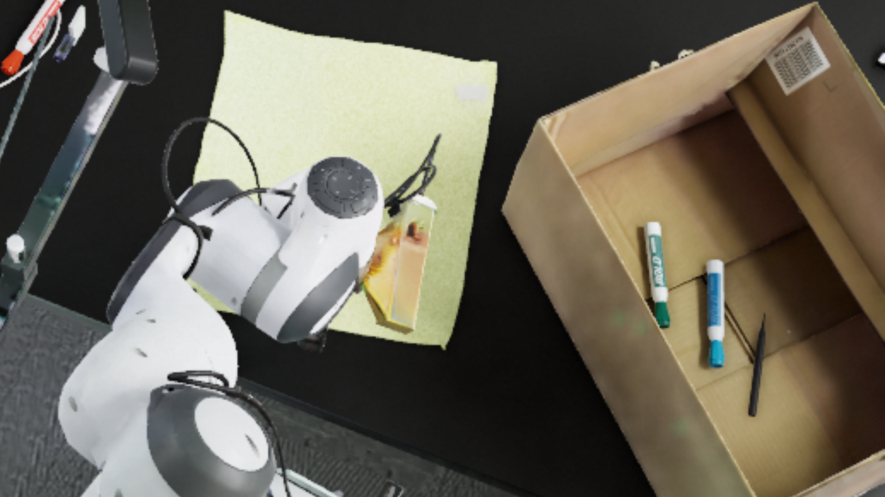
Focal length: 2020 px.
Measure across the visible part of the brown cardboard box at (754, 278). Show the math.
True size ≈ 48.8 cm
Opposite edges: (649, 71), (864, 495)
Size in pixels = √((864 − 649)² + (495 − 71)²) = 475 px
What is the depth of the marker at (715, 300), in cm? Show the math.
True size ≈ 9.4 cm
Opposite edges: (715, 259), (715, 339)
Size in pixels = 339 − 259 = 80 px
Depth = focal length × true size ÷ size in pixels = 2020 × 9.4 ÷ 80 = 237.3 cm
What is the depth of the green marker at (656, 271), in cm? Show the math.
True size ≈ 9.2 cm
Opposite edges: (651, 222), (660, 300)
Size in pixels = √((660 − 651)² + (300 − 222)²) = 79 px
Depth = focal length × true size ÷ size in pixels = 2020 × 9.2 ÷ 79 = 235.2 cm
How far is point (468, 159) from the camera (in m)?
2.36
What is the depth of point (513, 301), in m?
2.29
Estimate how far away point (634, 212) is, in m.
2.34
